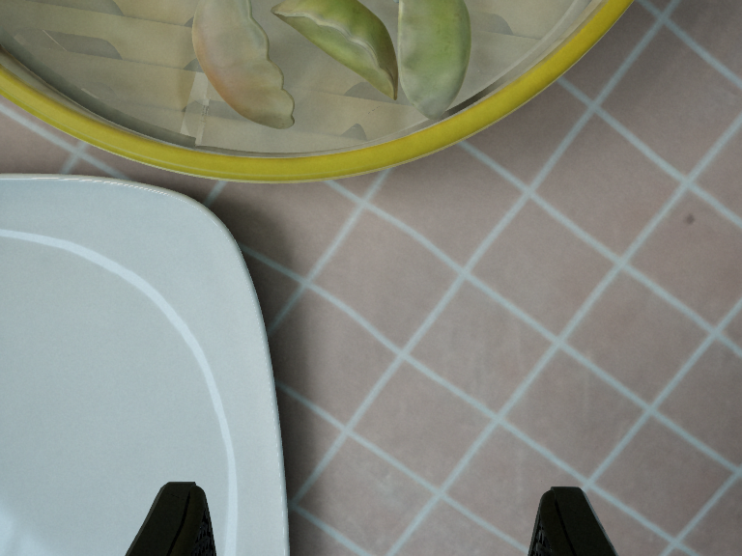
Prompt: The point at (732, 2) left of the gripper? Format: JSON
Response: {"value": false}

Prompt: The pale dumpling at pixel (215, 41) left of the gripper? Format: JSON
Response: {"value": true}

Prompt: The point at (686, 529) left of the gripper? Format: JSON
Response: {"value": false}

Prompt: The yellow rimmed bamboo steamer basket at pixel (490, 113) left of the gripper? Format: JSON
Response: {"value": false}

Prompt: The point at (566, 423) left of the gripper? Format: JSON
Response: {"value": false}

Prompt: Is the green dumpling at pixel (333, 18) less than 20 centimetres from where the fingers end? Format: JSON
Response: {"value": true}

